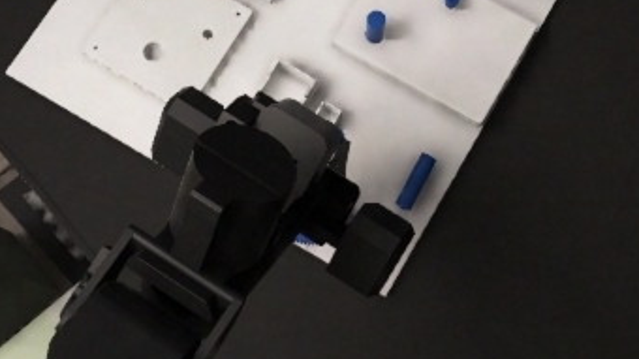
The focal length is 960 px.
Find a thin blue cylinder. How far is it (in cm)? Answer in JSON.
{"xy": [406, 198], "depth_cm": 79.9}
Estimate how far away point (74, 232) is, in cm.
81.0
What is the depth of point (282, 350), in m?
0.79
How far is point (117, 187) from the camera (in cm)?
82.0
